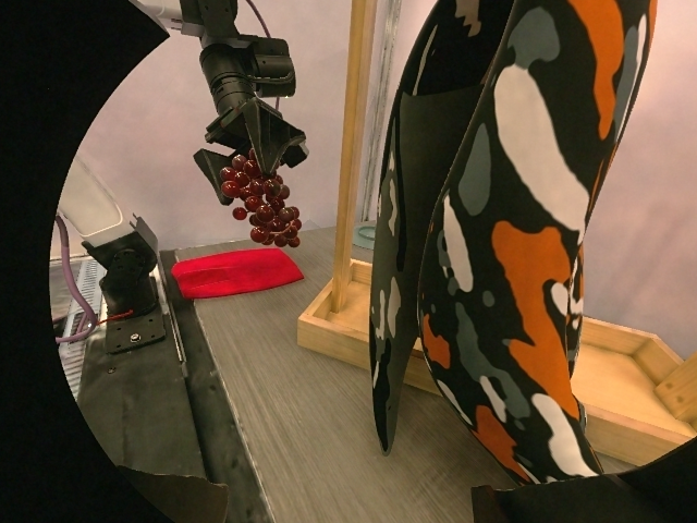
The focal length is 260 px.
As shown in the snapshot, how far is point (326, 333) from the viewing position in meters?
0.382

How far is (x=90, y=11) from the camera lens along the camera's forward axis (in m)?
0.012

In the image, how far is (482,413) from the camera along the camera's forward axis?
157 millimetres

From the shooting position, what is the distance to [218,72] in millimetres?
338

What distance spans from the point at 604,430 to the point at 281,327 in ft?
1.462

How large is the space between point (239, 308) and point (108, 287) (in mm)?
185

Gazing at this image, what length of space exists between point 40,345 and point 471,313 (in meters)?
0.156

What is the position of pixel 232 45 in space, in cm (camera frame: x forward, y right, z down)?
(36.0, -16.2, -30.2)

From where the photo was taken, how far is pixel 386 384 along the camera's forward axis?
0.756 ft

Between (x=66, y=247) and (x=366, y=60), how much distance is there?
0.442 metres

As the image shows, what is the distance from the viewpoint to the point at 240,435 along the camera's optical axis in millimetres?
299

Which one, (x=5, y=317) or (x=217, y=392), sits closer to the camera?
(x=5, y=317)

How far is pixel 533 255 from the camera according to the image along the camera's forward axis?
11.7 centimetres

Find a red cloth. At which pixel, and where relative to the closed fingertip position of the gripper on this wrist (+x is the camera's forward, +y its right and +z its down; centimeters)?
(267,275), offset (48.9, -18.3, -4.4)

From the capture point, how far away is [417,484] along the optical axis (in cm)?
26.4

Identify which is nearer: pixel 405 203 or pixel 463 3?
pixel 463 3

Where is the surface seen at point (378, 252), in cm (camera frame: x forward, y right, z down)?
(19.6, 2.3, -0.7)

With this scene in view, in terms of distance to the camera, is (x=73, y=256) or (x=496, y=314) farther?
(x=73, y=256)
